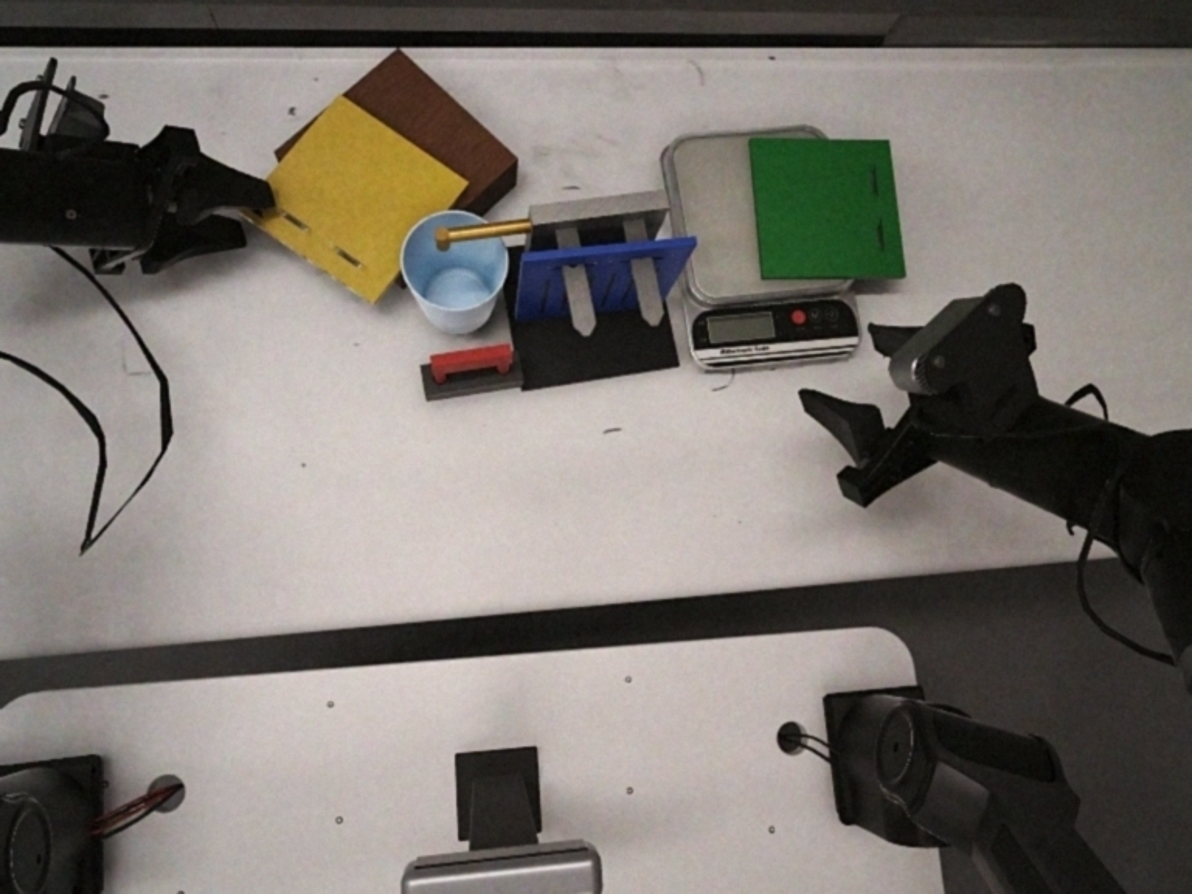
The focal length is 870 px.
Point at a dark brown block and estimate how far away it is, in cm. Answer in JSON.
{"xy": [461, 145], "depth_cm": 67.0}
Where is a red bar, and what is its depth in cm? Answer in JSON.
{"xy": [444, 367], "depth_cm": 62.0}
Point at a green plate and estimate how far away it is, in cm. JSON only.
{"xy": [814, 216], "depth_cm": 69.9}
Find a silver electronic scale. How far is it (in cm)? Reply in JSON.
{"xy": [756, 328], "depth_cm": 69.7}
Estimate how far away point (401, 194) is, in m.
0.65
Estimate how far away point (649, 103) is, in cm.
74.9
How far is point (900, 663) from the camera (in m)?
0.69
